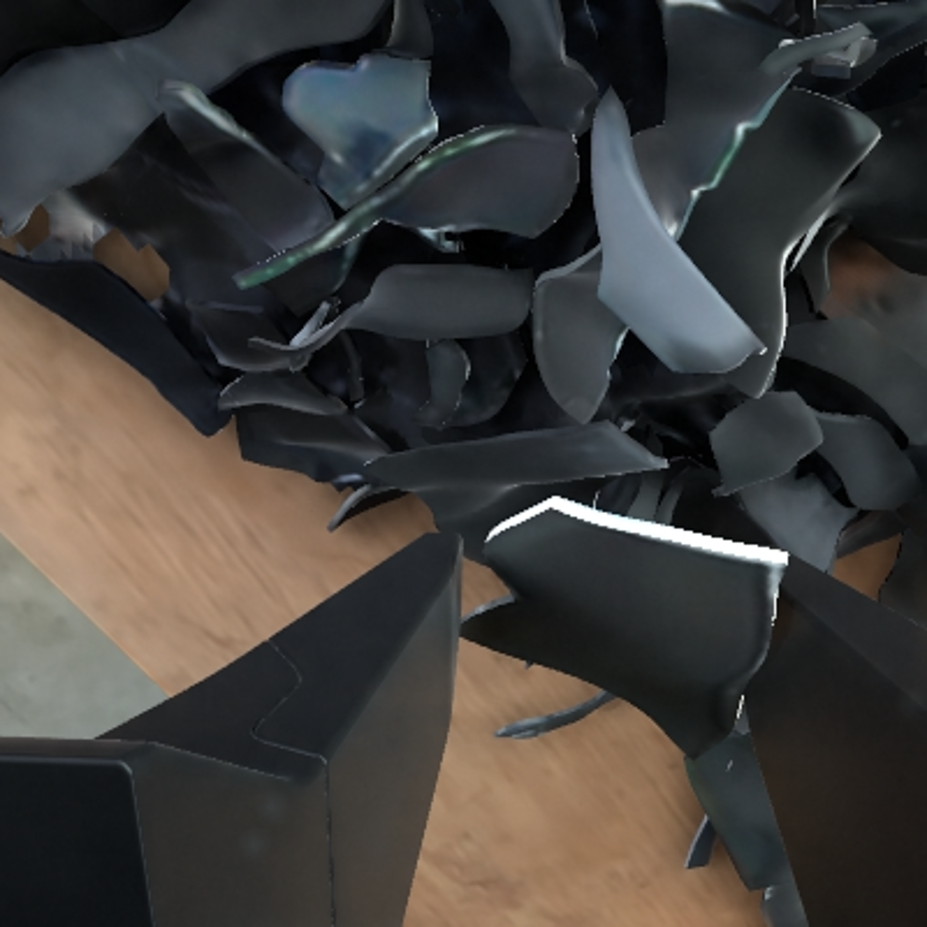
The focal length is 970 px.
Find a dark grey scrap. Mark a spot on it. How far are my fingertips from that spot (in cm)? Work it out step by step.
Where the fingertips would meet: at (586, 583), depth: about 11.1 cm
Dark grey scrap: at (596, 599), depth: about 10.0 cm
Ahead = object depth - fingertip depth = 10.0 - 11.1 = -1.1 cm
Right of the fingertips: about 0.0 cm
Down from the fingertips: about 0.0 cm
Straight-line distance = sqrt(ahead^2 + right^2 + down^2) = sqrt((-1.1)^2 + 0.0^2 + 0.0^2) = 1.1 cm
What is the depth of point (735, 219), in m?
0.152
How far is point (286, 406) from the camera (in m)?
0.194
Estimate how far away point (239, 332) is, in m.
0.173
